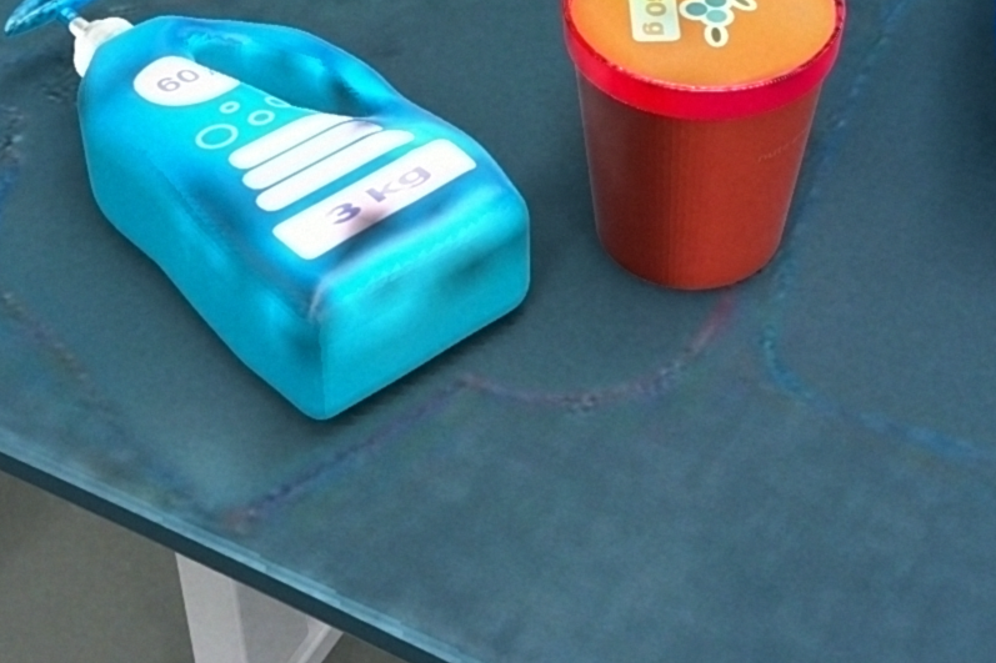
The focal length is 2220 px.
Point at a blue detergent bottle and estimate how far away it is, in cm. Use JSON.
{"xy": [241, 217], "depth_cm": 89.5}
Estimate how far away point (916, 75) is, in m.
1.075
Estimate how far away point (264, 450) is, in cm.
90.7
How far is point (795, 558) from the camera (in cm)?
86.5
